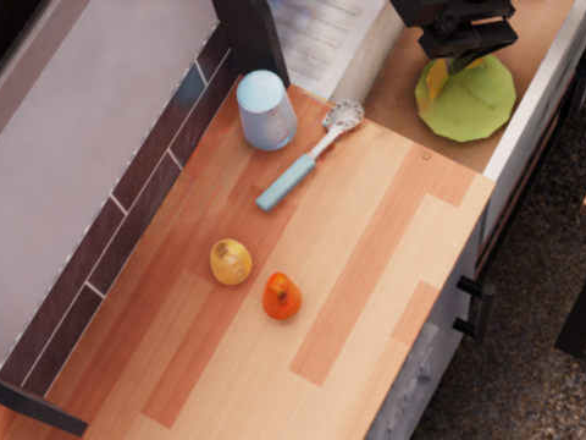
Input: What is the Euclidean distance between the orange carrot @ column 286, row 291 and pixel column 476, row 34?
Output: My estimate is 261 millimeters.
Input: How much distance separates the camera from the orange carrot @ column 286, row 291?
Output: It's about 828 millimeters away.
Input: Less than 800 millimeters between the lens and pixel column 495, row 408? Yes or no?
Output: no
Input: Range to pixel column 476, row 34?
Output: It's roughly 874 millimeters from the lens.
Input: How far is pixel column 259, row 22 from me, looking through this camera?
Output: About 826 millimeters from the camera.
Input: 400 millimeters: is pixel column 226, row 209 farther than that from the camera? Yes or no?
Output: yes
Input: Estimate the distance that separates pixel column 226, row 209 and pixel column 177, row 224.
Output: Around 43 millimeters, point to point.
